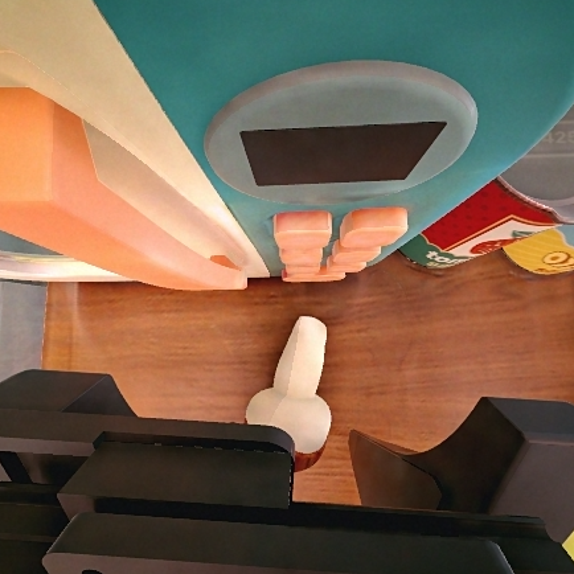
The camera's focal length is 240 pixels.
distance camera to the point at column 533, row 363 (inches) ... 5.9
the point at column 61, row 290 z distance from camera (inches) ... 6.9
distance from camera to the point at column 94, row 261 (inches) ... 2.5
